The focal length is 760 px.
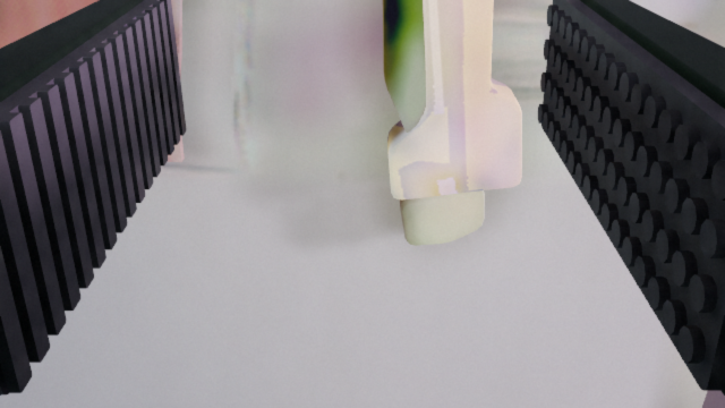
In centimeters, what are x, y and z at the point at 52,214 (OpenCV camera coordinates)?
(-2.9, 0.1, 7.2)

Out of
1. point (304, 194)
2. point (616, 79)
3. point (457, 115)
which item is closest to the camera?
point (616, 79)

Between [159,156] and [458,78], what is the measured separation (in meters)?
0.107

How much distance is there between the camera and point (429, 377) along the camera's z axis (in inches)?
10.10

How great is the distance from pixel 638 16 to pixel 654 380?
0.194 meters

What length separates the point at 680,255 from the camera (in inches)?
2.60

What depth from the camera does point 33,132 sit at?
0.068m

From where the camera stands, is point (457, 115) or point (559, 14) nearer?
point (559, 14)

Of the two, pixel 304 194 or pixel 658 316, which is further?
pixel 304 194

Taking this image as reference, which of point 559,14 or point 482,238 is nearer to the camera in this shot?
point 559,14

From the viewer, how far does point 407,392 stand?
259 mm

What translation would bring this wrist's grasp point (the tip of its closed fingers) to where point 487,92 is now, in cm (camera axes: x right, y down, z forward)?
(3.3, -0.6, 7.6)

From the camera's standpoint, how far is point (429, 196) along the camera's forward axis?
0.692 feet

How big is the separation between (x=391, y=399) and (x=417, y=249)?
0.059m

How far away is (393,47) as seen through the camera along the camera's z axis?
0.194 meters

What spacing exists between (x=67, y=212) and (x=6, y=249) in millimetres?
13

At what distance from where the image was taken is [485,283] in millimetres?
240

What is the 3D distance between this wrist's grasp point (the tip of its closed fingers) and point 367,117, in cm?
9.5

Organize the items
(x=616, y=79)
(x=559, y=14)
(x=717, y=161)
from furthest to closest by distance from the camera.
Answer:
(x=559, y=14), (x=616, y=79), (x=717, y=161)

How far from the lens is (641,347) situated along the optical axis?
9.85 inches

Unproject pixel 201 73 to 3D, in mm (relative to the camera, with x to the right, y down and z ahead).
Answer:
(-45, -37, 212)

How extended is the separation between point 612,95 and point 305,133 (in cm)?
13.9

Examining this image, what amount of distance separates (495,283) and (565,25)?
145 mm

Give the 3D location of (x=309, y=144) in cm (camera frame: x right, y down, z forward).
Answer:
(-1.5, -1.7, 22.1)

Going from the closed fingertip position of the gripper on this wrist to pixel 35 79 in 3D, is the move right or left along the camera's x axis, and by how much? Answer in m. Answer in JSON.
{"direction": "left", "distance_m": 0.032}

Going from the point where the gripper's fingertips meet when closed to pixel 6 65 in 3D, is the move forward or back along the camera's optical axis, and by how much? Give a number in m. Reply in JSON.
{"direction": "back", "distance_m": 0.046}

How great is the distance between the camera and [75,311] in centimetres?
24.7
